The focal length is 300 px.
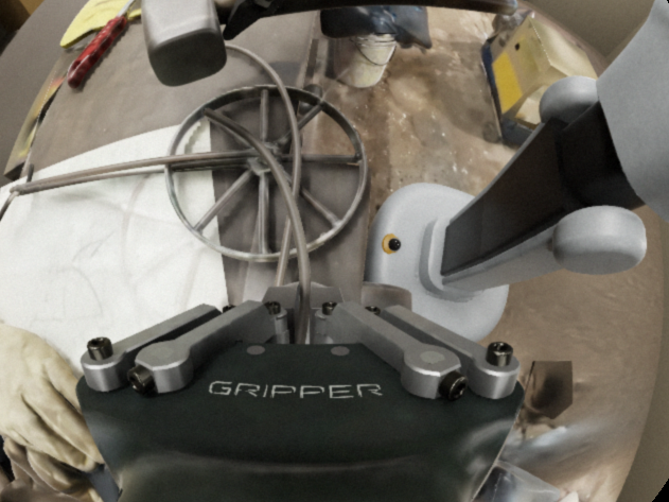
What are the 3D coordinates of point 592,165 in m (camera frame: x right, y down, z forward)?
(0.313, -0.098, 0.252)

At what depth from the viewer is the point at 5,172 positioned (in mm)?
192

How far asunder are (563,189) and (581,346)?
1.586m

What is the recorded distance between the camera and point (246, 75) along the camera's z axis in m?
0.246

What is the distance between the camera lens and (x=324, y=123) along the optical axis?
1263 mm

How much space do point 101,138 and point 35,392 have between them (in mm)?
242

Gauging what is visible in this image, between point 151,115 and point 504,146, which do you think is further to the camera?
point 504,146

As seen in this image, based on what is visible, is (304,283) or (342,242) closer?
(304,283)

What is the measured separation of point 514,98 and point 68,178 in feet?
4.994

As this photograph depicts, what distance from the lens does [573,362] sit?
1.205 m

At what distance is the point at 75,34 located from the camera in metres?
0.222

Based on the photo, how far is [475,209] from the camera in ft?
2.127

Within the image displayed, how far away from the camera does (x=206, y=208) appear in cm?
21.6

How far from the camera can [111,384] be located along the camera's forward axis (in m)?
0.041

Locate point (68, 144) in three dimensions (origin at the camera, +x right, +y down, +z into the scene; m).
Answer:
(-0.282, -0.112, 0.209)

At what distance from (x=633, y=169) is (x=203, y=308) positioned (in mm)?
374

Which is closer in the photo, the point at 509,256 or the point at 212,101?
the point at 212,101
